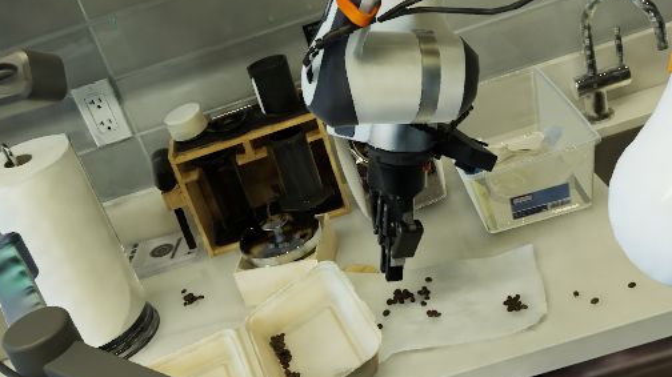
the silver lid located at (278, 235) depth from viewpoint	124.3 centimetres
lens-to-white paper towel sheet located at (464, 312) distance	108.4 centimetres
range to the takeout clamshell container located at (340, 324)	109.9 centimetres
measured distance the white paper towel sheet located at (464, 312) to the spot at pixel (156, 320)	48.5 centimetres
3D distance between the spot at pixel (319, 52) and the silver lid located at (278, 235)	47.0 centimetres
the spot at pixel (92, 192) depth value	117.0 centimetres
the spot at pixel (352, 217) observed depth	139.7 centimetres
